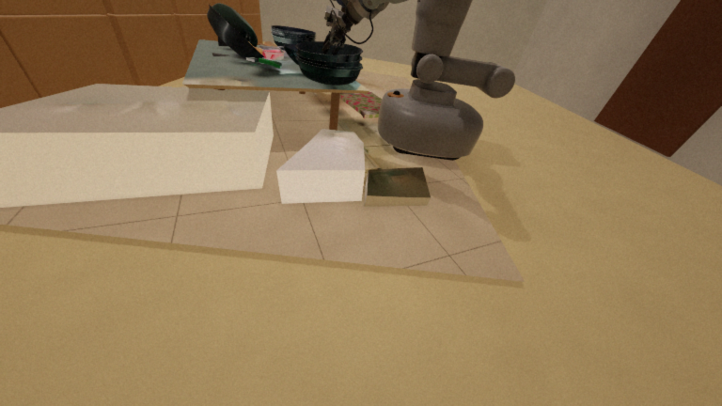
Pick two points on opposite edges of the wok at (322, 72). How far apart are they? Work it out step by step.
Actual size: about 27.8 cm
Edges: (300, 69), (357, 77)
Apparent size = sqrt((357 - 300)^2 + (77 - 69)^2) = 58 px
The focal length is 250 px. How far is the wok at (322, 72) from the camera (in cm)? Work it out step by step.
Distance = focal length * actual size / apparent size = 250 * 27.8 / 58 = 119.8 cm
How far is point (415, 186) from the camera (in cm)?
105.1
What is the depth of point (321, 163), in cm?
91.2
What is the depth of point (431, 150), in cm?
127.3
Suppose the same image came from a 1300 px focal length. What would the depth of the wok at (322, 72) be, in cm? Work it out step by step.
Distance = focal length * actual size / apparent size = 1300 * 27.8 / 58 = 623.1 cm
